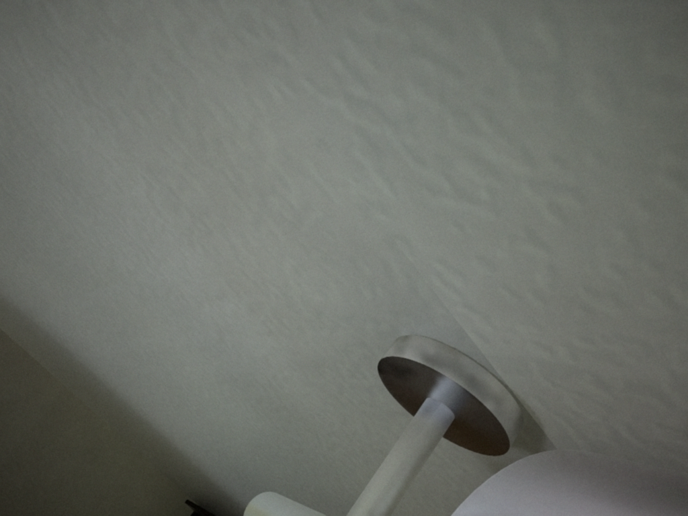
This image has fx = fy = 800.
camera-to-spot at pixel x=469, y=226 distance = 19 centimetres
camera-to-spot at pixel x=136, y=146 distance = 28 centimetres
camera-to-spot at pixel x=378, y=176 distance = 20 centimetres
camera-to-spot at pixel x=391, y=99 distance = 17 centimetres
